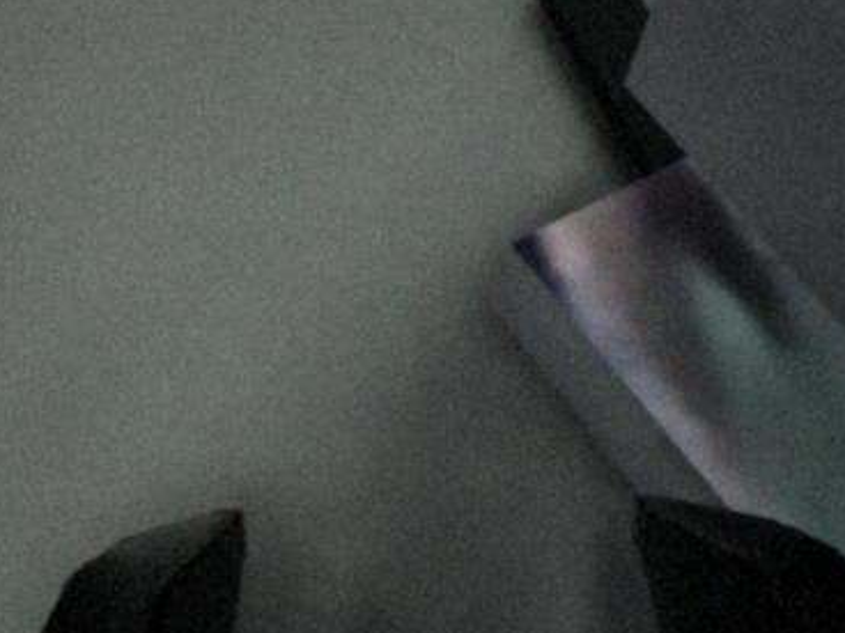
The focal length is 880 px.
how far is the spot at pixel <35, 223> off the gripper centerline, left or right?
It comes to 5.7 cm left.
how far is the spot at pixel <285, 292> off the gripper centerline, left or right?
It comes to 2.1 cm left.
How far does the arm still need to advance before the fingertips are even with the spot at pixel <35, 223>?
4.3 cm from the fingertips.
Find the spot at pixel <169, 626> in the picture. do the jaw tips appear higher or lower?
In the picture, the jaw tips appear higher than the spot at pixel <169, 626>.
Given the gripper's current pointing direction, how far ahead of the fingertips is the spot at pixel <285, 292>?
3.7 cm in the pointing direction.
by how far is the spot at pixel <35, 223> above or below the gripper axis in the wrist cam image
Target offset 2.5 cm up.
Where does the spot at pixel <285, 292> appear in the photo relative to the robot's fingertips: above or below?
The spot at pixel <285, 292> appears above the robot's fingertips in the photo.
